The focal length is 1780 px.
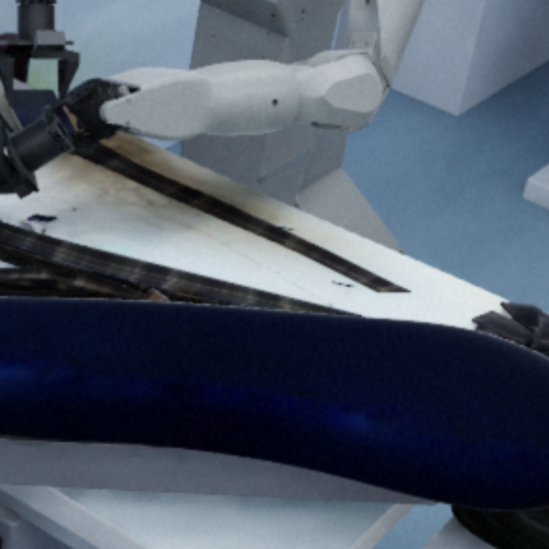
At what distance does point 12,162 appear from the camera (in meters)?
2.325

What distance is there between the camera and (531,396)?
2.015m

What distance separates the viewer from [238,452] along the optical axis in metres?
1.932

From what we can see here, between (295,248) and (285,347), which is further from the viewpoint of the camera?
(295,248)

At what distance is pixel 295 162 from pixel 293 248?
1.893 ft

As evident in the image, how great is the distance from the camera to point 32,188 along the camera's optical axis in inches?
92.69

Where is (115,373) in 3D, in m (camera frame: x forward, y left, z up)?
(1.911, 0.171, -0.107)

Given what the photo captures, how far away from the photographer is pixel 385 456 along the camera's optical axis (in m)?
1.906

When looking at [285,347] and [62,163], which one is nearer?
[285,347]

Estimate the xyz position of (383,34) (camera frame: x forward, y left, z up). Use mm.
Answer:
(2626, -160, 353)

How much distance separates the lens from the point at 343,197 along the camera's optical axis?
3.344 meters

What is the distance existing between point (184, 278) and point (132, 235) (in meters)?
0.152

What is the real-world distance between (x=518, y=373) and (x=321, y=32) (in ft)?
3.493

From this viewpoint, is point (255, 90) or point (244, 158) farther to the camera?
point (244, 158)

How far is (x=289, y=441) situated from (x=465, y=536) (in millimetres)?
357

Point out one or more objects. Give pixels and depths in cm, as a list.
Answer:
- dark tartan strap [175,190]: 263.8 cm

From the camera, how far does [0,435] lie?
193.7 cm

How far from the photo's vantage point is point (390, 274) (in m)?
2.542
